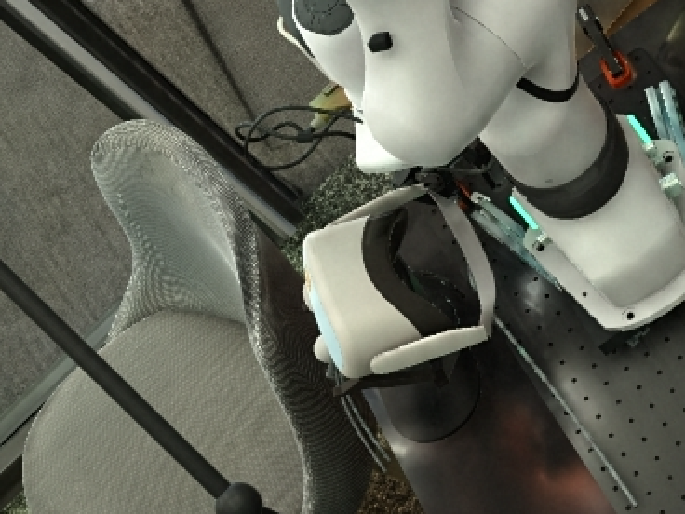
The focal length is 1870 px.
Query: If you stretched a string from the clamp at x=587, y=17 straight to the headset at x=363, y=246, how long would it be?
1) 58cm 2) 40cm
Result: 2
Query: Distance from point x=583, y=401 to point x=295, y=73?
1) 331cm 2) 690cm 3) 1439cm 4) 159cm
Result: 4
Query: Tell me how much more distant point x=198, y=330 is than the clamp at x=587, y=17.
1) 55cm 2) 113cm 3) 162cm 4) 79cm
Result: 1
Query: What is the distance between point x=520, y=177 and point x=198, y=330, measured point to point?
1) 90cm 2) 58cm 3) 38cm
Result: 1
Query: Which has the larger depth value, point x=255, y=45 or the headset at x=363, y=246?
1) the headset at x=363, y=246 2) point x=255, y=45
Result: 2
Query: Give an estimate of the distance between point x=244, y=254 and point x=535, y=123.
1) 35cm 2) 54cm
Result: 2
